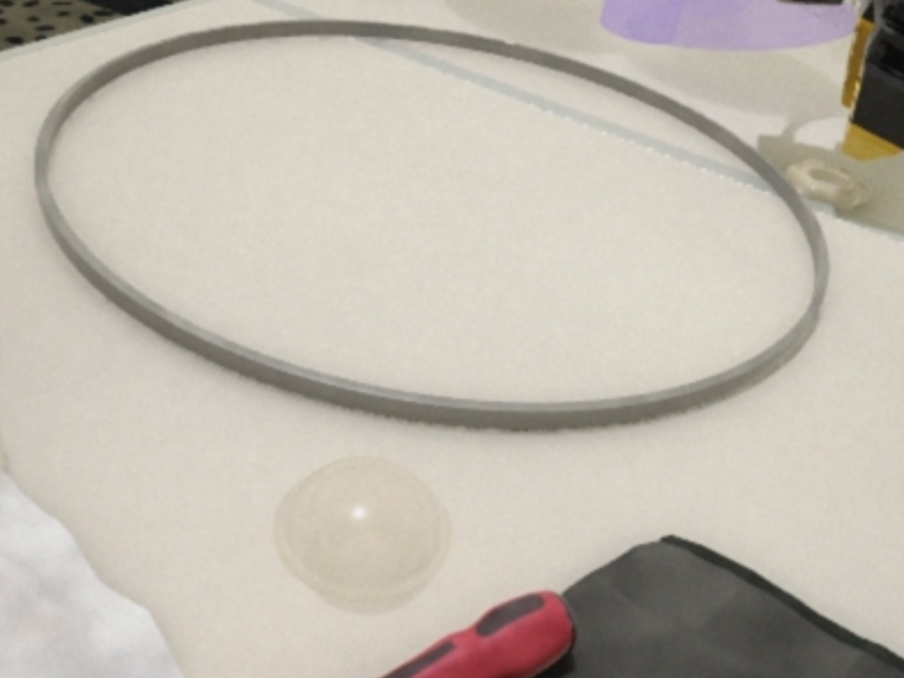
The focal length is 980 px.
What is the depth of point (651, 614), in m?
0.33
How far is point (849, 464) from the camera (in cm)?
43.1
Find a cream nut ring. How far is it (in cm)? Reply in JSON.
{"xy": [833, 174], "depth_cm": 68.1}
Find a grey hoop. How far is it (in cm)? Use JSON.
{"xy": [58, 114], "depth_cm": 53.1}
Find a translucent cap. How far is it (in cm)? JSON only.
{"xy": [372, 540], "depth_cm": 30.5}
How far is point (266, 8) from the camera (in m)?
0.75
